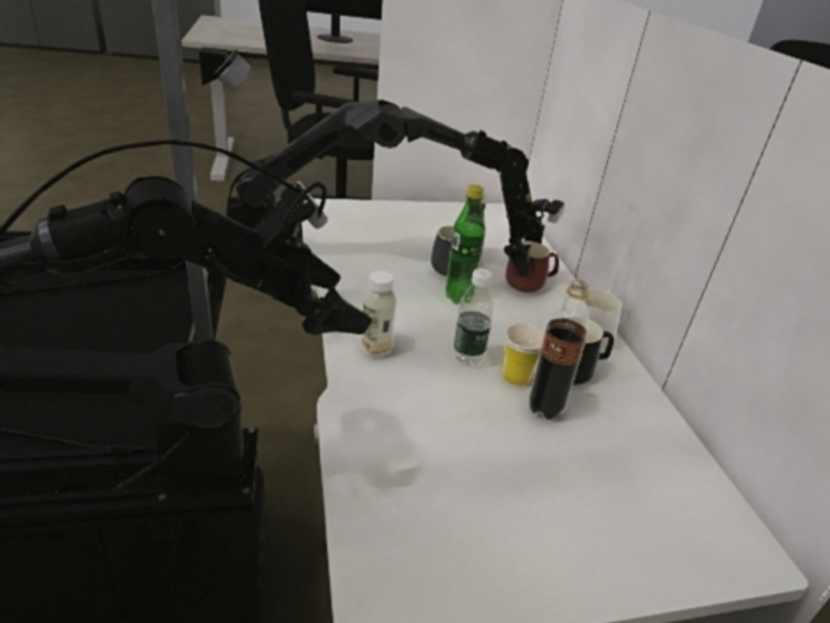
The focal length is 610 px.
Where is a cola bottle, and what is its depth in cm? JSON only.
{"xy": [568, 338], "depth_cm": 89.2}
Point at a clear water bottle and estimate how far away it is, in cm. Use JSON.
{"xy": [469, 328], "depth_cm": 102.6}
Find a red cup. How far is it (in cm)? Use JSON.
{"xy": [538, 277], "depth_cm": 129.2}
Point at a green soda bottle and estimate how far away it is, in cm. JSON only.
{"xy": [471, 219], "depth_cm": 114.4}
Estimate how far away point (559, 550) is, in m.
0.78
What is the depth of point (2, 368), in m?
0.59
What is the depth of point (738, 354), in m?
0.91
